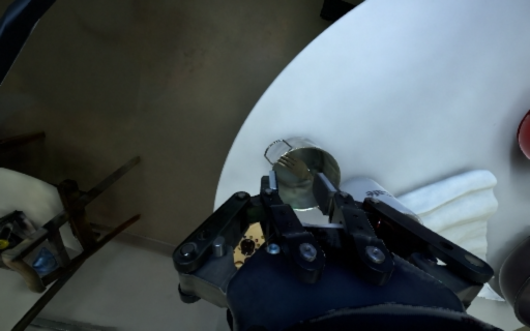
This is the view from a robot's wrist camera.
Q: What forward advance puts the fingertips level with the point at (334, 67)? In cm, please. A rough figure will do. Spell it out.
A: thirteen centimetres
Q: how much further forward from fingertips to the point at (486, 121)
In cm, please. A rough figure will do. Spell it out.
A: thirteen centimetres
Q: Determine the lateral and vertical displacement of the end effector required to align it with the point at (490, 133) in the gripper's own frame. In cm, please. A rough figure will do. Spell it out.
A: right by thirty-three centimetres, then up by two centimetres
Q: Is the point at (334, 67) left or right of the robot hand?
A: right
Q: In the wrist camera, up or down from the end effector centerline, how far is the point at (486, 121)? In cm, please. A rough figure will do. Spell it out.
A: up by four centimetres
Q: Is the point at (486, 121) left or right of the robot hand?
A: right
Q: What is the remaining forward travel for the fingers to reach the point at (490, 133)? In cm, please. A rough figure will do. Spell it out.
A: thirteen centimetres
